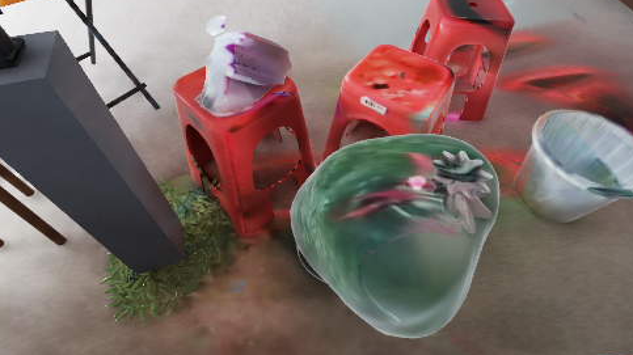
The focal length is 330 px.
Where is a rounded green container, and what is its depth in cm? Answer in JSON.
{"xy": [409, 223], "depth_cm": 55.1}
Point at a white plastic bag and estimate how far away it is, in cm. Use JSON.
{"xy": [237, 58], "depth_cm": 83.3}
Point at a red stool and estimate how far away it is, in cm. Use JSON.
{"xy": [209, 130], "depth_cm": 86.0}
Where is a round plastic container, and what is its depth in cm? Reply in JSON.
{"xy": [574, 186], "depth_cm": 102.0}
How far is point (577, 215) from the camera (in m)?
1.137
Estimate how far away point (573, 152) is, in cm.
126.0
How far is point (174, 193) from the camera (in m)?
1.205
